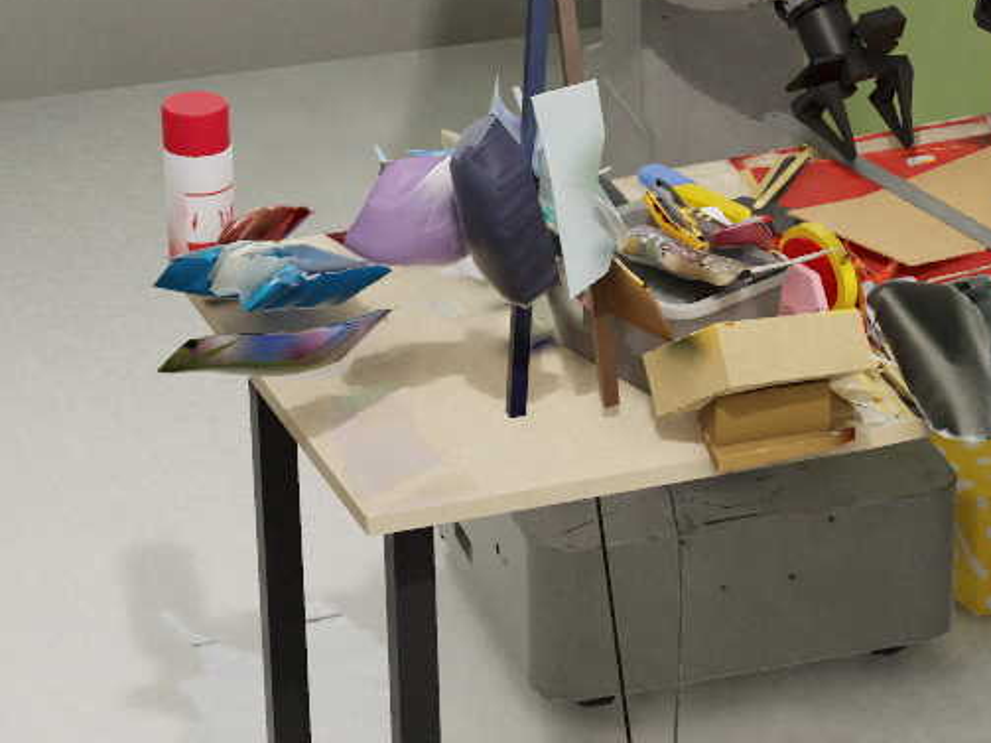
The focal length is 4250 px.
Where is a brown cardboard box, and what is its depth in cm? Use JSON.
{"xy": [751, 387], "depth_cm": 364.8}
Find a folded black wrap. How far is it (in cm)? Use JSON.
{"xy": [915, 316], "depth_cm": 387.7}
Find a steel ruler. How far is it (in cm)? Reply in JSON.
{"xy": [942, 207], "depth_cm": 414.7}
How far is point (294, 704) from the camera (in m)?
4.084
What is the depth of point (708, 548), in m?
4.634
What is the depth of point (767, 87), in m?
4.564
